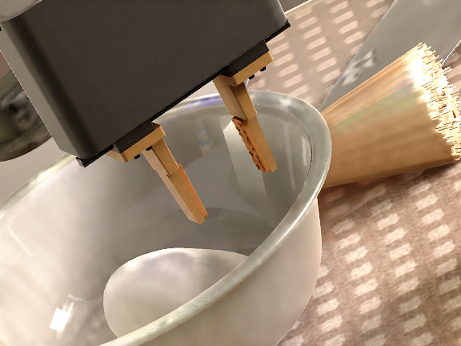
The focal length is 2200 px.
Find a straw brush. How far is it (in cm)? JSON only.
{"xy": [394, 116], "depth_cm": 130.4}
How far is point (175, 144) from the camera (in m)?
1.353
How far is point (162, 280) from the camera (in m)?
1.259
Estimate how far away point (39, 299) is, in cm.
133.4
